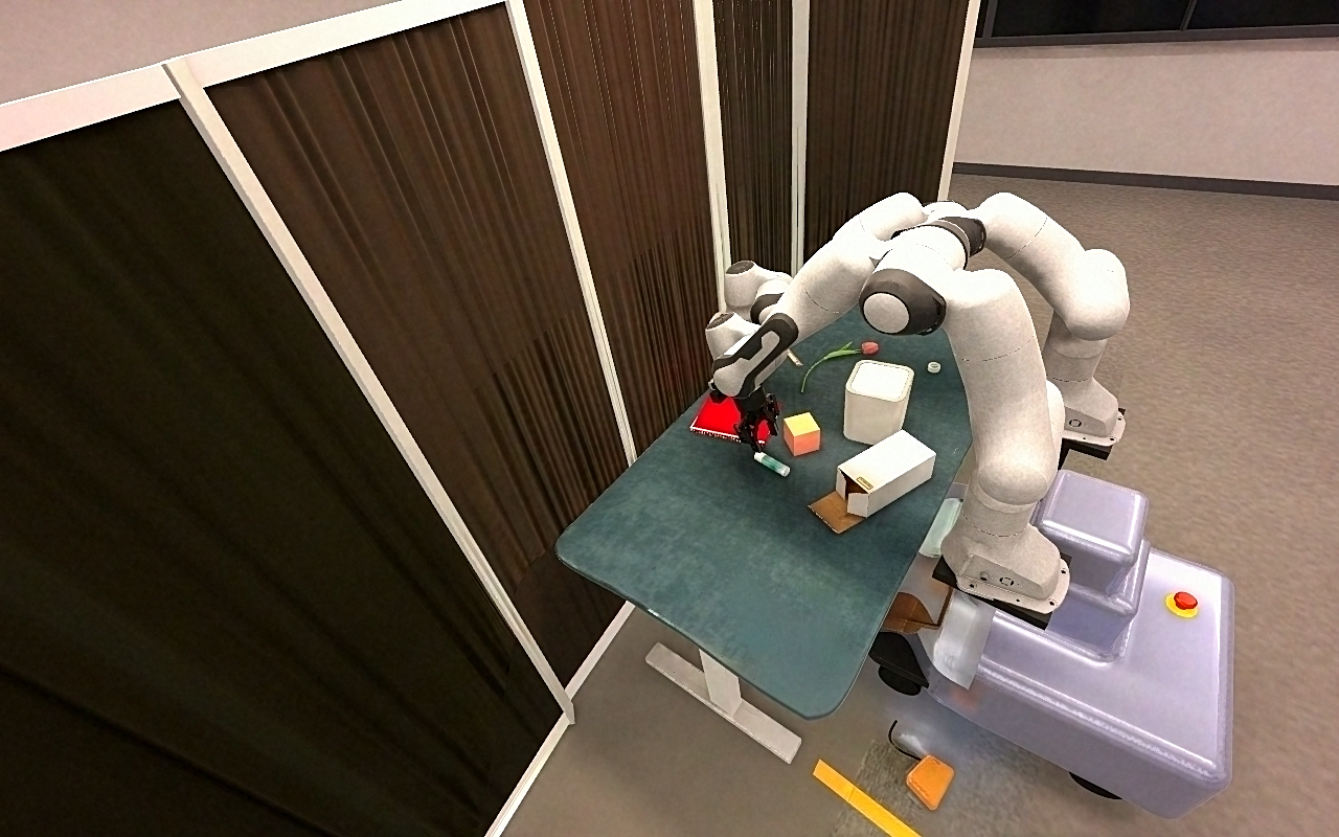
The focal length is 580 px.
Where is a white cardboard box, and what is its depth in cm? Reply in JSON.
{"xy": [839, 511], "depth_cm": 131.6}
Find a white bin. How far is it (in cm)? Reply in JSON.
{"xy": [870, 410], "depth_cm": 138.0}
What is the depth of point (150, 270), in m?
0.654
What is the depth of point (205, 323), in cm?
71.3
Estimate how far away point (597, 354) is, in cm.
145.9
